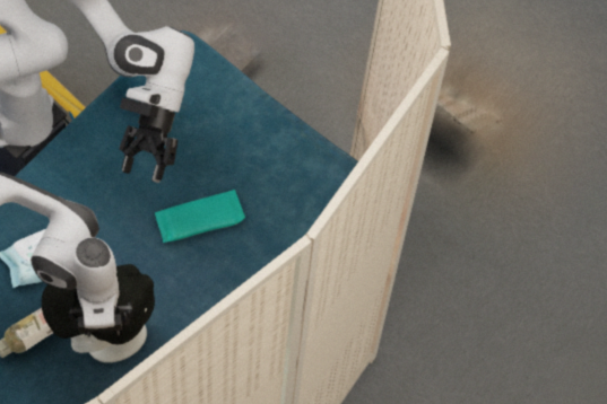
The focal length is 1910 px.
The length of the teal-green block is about 0.20m.
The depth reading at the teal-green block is 4.60m.
